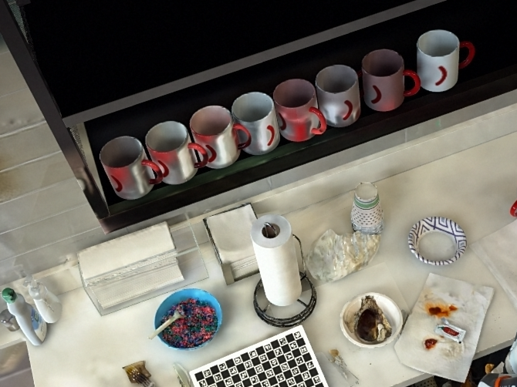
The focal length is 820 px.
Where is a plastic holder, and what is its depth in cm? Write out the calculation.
Pixel: (168, 268)
Endpoints: (84, 290), (199, 250)
Apparent size = √((199 − 84)² + (290 − 250)²) = 122 px
Real size ≈ 30.6 cm
Distance = focal length × real size ÷ apparent size = 820 × 30.6 ÷ 122 = 205.7 cm
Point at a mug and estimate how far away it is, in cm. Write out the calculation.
Pixel: (432, 66)
Endpoints: (424, 88), (453, 33)
Apparent size = √((453 − 424)² + (88 − 33)²) = 62 px
Real size ≈ 12.1 cm
Distance = focal length × real size ÷ apparent size = 820 × 12.1 ÷ 62 = 160.0 cm
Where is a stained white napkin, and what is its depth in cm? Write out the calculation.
Pixel: (464, 311)
Endpoints: (409, 314), (479, 336)
Apparent size = √((479 − 409)² + (336 − 314)²) = 73 px
Real size ≈ 17.9 cm
Distance = focal length × real size ÷ apparent size = 820 × 17.9 ÷ 73 = 201.1 cm
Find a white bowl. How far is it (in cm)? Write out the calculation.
Pixel: (349, 328)
Endpoints: (339, 320), (402, 320)
Apparent size = 402 − 339 = 63 px
Real size ≈ 15.7 cm
Distance = focal length × real size ÷ apparent size = 820 × 15.7 ÷ 63 = 204.3 cm
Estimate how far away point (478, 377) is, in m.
2.506
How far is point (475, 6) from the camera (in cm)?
178.5
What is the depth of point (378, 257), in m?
2.210
